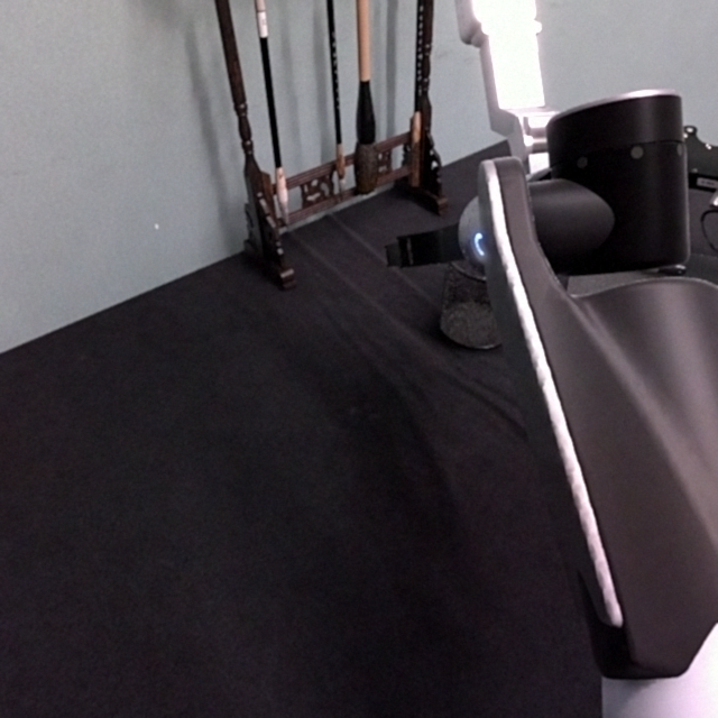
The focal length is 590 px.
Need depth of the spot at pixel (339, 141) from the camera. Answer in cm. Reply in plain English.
The depth is 68.9 centimetres.
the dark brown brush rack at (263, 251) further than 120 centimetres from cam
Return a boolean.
False
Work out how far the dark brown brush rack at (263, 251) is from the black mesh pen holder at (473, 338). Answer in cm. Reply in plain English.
Straight line: 27.7 centimetres.
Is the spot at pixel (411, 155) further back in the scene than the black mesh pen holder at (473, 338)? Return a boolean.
True
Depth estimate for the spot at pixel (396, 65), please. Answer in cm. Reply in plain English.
Close to 77.0 centimetres.
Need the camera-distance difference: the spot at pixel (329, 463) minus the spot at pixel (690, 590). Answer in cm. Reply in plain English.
The gap is 36.5 centimetres.
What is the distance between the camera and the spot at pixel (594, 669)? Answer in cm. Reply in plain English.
The spot at pixel (594, 669) sits about 42.2 centimetres away.
